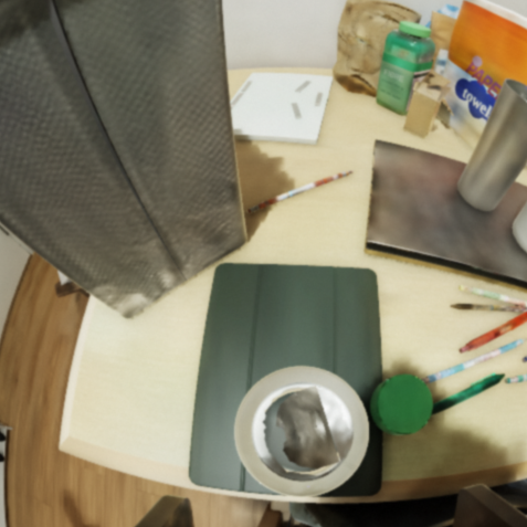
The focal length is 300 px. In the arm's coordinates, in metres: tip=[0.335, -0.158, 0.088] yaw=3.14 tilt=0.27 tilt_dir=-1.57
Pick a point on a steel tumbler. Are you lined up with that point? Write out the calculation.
Steel tumbler: pixel (517, 139)
Going straight down, the gripper lands at: (312, 480)
Error right in the image ≈ 0.257 m
Error up in the image ≈ 0.313 m
Image right, in the arm's axes = (cos(yaw), sin(yaw)) = (cos(3.14), sin(3.14)) = (-1.000, 0.002)
Image up, in the arm's axes = (-sin(yaw), cos(yaw)) = (-0.002, -1.000)
Move = error right × image right + error up × image up = 0.257 × (-1.000, 0.002) + 0.313 × (-0.002, -1.000) = (-0.258, -0.312) m
Target = tip + move = (0.335, -0.158) + (-0.258, -0.312) = (0.077, -0.470) m
Distance to move = √((-0.258)² + (-0.312)²) = 0.405 m
Lined up (within 0.02 m)? 0.405 ≥ 0.02, so no
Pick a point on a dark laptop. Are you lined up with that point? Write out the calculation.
Dark laptop: pixel (423, 222)
Going straight down, the gripper lands at: (312, 480)
Error right in the image ≈ 0.162 m
Error up in the image ≈ 0.278 m
Image right, in the arm's axes = (cos(yaw), sin(yaw)) = (cos(3.14), sin(3.14)) = (-1.000, 0.002)
Image up, in the arm's axes = (-sin(yaw), cos(yaw)) = (-0.002, -1.000)
Move = error right × image right + error up × image up = 0.162 × (-1.000, 0.002) + 0.278 × (-0.002, -1.000) = (-0.163, -0.278) m
Target = tip + move = (0.335, -0.158) + (-0.163, -0.278) = (0.172, -0.436) m
Distance to move = √((-0.163)² + (-0.278)²) = 0.322 m
Lined up (within 0.02 m)? 0.322 ≥ 0.02, so no
